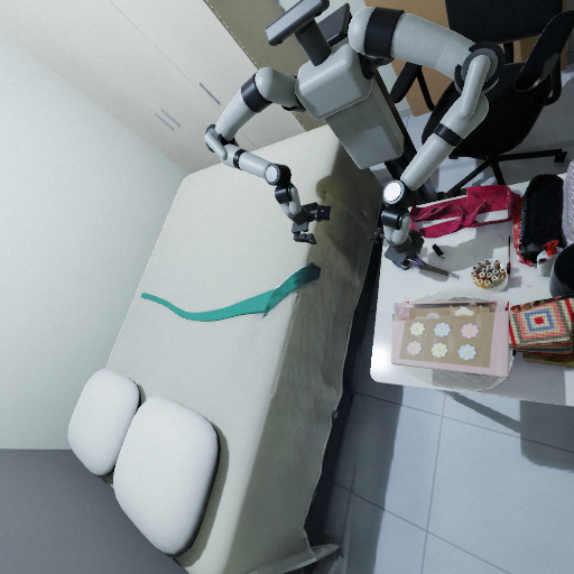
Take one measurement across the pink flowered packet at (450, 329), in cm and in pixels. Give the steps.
Real size ≈ 16.6 cm
Endpoints: (450, 301), (450, 371)
Size in the image = 371 - 301 = 70 px
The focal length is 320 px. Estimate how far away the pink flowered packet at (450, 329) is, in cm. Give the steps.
Distance from the camera = focal length × real size / size in the image = 320 × 16.6 / 70 = 75.9 cm
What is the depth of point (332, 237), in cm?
143.4
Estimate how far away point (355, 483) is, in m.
1.58
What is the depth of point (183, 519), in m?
1.05
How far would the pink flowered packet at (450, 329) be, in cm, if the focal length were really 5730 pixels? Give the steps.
Distance from the camera = focal length × real size / size in the image = 5730 × 16.6 / 70 = 1358.8 cm
